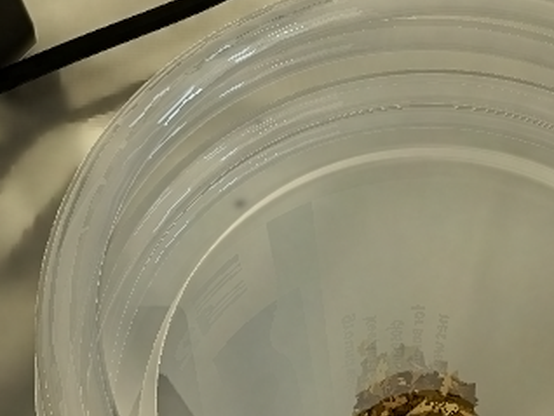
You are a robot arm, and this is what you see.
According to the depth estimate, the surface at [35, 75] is 17.5 centimetres from the camera.
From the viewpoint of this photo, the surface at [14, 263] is 16.7 centimetres away.
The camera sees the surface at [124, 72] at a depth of 19.3 centimetres.
